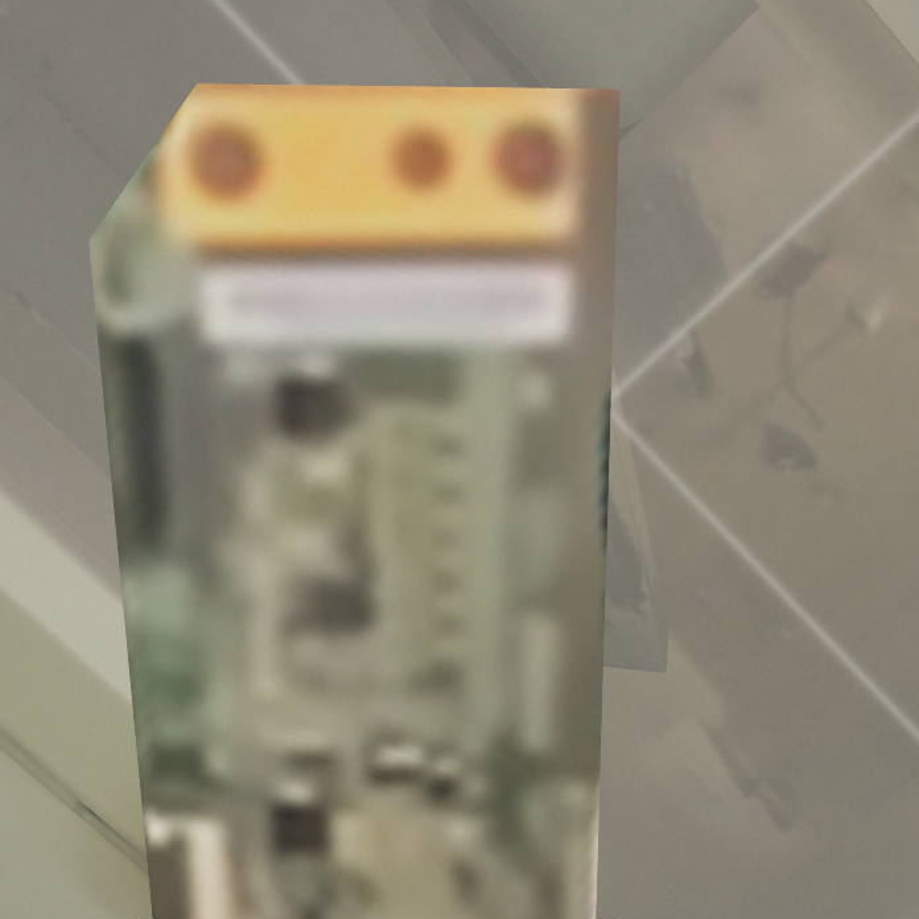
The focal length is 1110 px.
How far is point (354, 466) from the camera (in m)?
0.085
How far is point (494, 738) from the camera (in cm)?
9.0
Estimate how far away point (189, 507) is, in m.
0.086
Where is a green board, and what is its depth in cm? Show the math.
Position in the image: (440, 347)
Edge pixels: (122, 598), (604, 604)
Span in pixels = √((604 − 122)² + (604 − 598)²) = 482 px
Physical span ≈ 3.8 cm
Depth = focal length × physical span / span in pixels = 1110 × 3.8 / 482 = 8.8 cm
